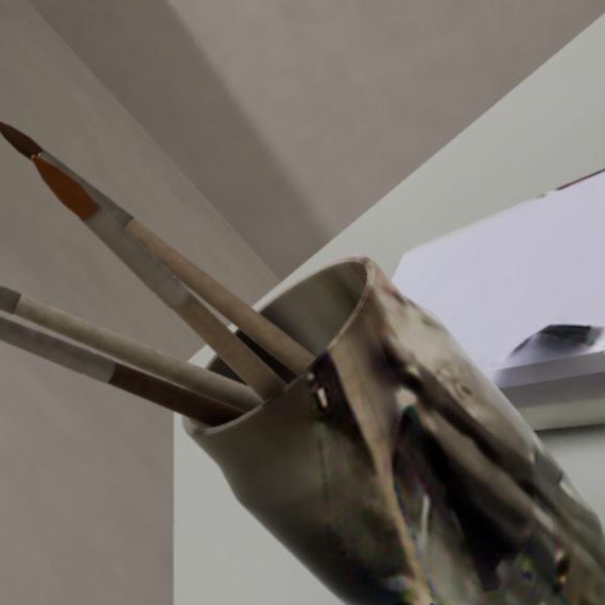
I'm wondering how far the point at [330, 435] is from the paintbrush cup at [436, 451]. Report lengths in m. 0.026 m
The brush at [21, 335] and the point at [119, 344]: which of them is farther from the lens? the point at [119, 344]
Camera-to-paintbrush cup at [436, 451] range? Report lengths in m. 0.270 m
Estimate, in the real 3D scene, the distance from the brush at [21, 335] to the point at [119, 344]. Report lengths in m. 0.043 m
how far between the point at [370, 294] and the point at [518, 368]
Report lengths in m. 0.117 m
What's the camera depth reading for the point at [376, 455]? Report lengths in m. 0.264 m
Is the point at [383, 334] or the point at [518, 368] the nearer one? the point at [383, 334]
what depth is the point at [370, 294] at
Report lengths in m. 0.272 m
